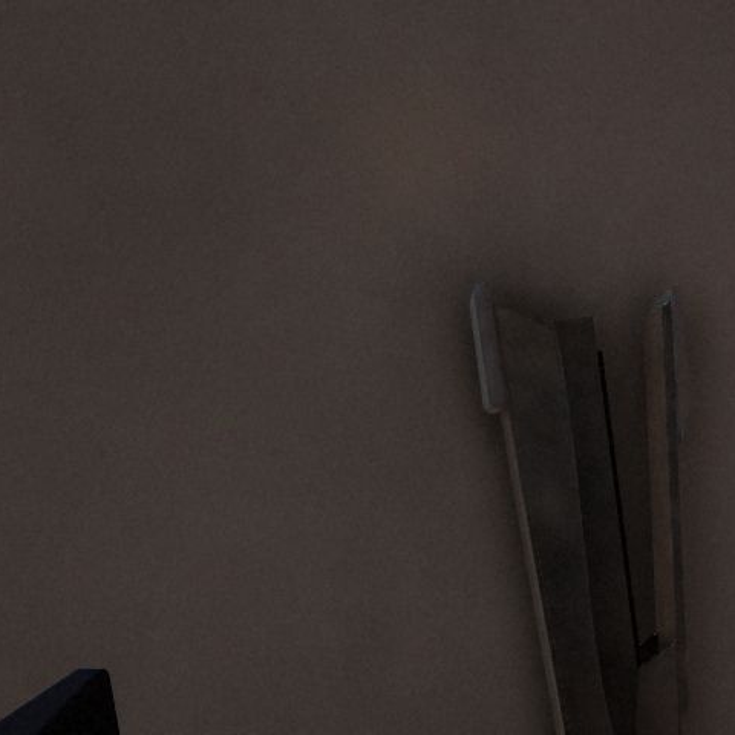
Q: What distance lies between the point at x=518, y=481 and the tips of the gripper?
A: around 8 cm
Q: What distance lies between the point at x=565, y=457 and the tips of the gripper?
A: around 8 cm
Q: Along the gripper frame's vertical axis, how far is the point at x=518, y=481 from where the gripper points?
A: 2 cm down
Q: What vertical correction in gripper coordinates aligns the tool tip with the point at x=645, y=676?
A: 5 cm down
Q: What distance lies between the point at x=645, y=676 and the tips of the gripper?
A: around 8 cm
